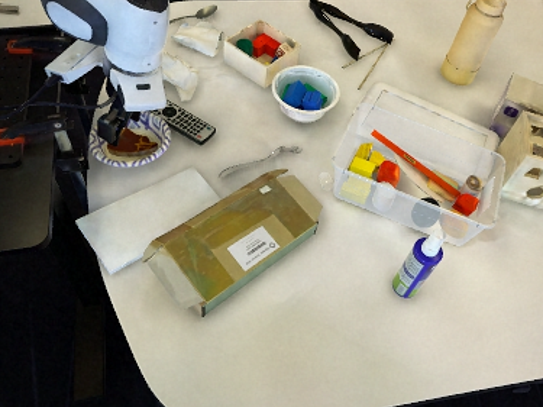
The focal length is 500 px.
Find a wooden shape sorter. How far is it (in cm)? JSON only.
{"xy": [524, 167], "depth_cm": 102.6}
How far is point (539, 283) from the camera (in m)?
0.991
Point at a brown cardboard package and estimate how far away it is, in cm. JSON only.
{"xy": [226, 254], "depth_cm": 83.8}
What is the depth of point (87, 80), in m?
2.087
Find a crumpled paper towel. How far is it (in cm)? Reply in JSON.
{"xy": [180, 76], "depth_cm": 111.0}
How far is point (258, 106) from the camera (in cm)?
114.0
